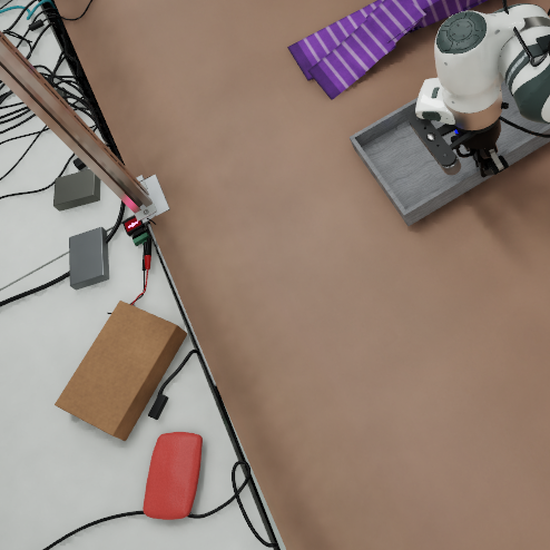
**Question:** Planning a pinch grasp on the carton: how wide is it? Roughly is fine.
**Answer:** Around 5 in, I'd say.

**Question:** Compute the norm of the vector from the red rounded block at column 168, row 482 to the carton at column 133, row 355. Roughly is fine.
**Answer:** Looks like 9 in.

